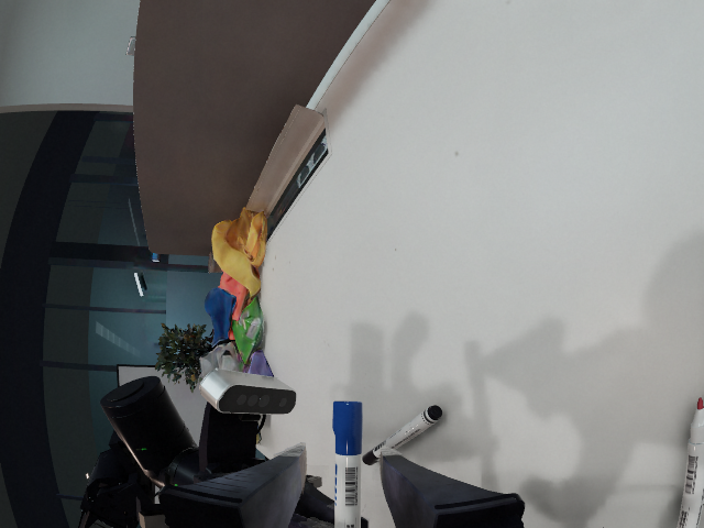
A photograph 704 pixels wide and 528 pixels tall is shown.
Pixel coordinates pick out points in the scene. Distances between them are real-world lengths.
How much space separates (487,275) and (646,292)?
117mm

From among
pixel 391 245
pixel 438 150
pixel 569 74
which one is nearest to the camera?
pixel 569 74

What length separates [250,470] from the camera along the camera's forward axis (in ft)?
0.296

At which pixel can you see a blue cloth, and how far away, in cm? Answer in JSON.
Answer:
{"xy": [217, 303], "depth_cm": 77.3}

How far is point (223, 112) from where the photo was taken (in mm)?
480

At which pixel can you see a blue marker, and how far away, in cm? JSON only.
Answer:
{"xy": [350, 499], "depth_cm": 13.2}

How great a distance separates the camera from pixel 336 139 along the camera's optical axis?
0.438m

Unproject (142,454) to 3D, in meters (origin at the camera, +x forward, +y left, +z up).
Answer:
(0.171, 0.166, -0.151)

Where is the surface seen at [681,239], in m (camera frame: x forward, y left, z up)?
(0.094, -0.173, 0.013)

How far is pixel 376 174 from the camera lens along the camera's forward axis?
13.50 inches

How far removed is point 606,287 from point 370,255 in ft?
0.815

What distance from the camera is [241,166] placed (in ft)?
2.096

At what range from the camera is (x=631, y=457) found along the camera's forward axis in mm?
99

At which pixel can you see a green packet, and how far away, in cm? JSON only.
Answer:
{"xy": [249, 342], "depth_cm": 70.1}

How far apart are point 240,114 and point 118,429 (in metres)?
0.521

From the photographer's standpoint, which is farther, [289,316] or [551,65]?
[289,316]

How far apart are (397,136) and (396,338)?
212mm

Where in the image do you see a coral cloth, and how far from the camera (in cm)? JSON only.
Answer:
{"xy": [230, 286], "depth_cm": 78.0}

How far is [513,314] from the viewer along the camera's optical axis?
19.1cm

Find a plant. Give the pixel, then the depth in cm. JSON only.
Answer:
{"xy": [194, 345], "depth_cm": 83.8}

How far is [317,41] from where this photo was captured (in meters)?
0.380

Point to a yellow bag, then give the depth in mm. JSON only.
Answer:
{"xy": [228, 245], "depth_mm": 749}

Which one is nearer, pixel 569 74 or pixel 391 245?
pixel 569 74
